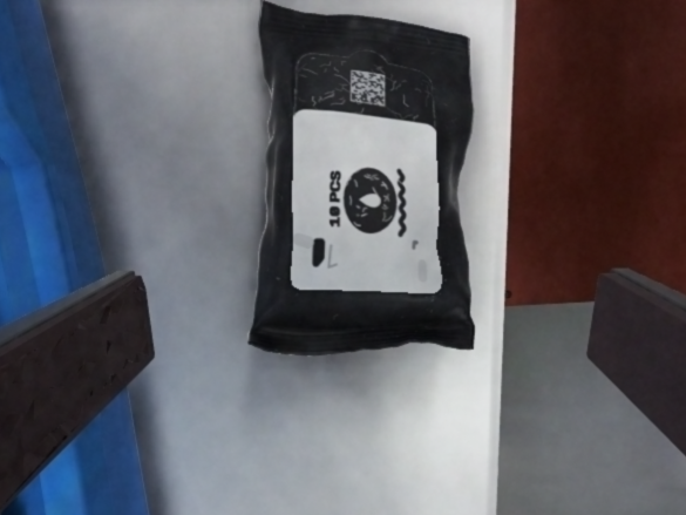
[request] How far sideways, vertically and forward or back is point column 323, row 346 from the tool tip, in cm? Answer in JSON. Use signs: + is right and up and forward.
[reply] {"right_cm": -1.8, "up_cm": -3.9, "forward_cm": 6.6}
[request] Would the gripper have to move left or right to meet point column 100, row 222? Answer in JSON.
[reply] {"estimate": "left"}
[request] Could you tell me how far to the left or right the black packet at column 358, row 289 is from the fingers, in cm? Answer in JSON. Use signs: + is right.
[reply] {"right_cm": -0.5}
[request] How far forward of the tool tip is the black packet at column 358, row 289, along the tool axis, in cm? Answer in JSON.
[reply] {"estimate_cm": 6.2}
